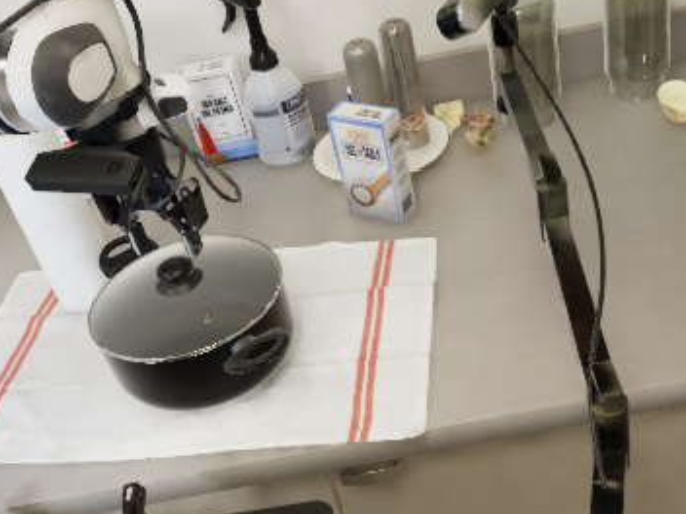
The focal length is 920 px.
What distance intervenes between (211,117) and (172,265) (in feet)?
1.75

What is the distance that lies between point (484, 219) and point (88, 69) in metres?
0.64

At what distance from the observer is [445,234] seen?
4.420 feet

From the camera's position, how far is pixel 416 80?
149.6 cm

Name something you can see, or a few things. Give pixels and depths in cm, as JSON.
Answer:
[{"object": "clear glass lid", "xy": [184, 318], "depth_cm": 110.7}]

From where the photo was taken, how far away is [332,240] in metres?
1.40

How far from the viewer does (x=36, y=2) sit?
898mm

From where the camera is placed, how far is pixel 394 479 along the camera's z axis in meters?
1.12

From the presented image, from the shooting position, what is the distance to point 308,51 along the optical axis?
1629 millimetres

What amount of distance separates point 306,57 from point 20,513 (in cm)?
89.8

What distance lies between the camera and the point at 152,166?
1047 millimetres

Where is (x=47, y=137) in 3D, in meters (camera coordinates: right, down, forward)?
(-0.376, -0.150, 1.246)

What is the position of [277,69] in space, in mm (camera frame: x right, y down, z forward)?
(-102, -303, 1555)

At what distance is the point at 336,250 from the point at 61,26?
565mm

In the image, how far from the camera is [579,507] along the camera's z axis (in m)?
1.16
